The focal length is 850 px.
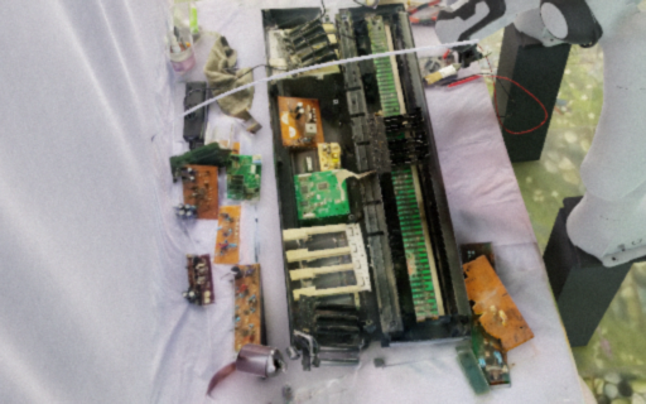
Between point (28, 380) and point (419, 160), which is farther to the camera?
point (419, 160)

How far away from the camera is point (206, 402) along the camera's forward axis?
5.851ft

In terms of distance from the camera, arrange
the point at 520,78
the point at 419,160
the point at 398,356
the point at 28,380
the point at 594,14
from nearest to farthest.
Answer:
the point at 28,380, the point at 594,14, the point at 398,356, the point at 419,160, the point at 520,78

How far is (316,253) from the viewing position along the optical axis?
188.0 cm

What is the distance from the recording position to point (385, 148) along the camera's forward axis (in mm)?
1982

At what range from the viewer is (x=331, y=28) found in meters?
2.201

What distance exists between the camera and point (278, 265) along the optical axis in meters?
1.925

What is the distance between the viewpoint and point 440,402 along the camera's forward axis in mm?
1749

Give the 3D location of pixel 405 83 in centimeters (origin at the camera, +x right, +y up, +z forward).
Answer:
(20.2, 28.9, 208.8)

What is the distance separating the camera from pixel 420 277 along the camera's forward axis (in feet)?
6.021

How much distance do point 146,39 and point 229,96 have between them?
0.284 metres

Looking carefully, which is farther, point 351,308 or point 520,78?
point 520,78

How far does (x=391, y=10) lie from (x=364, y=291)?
78.9 centimetres

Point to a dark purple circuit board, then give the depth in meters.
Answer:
(205,263), 1.938 meters

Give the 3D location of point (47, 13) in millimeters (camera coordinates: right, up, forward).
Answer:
(-395, 270, 1222)

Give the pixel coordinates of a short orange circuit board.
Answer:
[231,227]

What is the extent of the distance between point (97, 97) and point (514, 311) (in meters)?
0.955

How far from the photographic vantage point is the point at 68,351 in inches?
46.46

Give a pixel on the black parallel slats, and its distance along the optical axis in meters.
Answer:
[326, 347], 1.753 meters

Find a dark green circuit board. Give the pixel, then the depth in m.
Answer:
(481,340), 1.802 m

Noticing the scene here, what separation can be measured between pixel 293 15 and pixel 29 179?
1235 millimetres
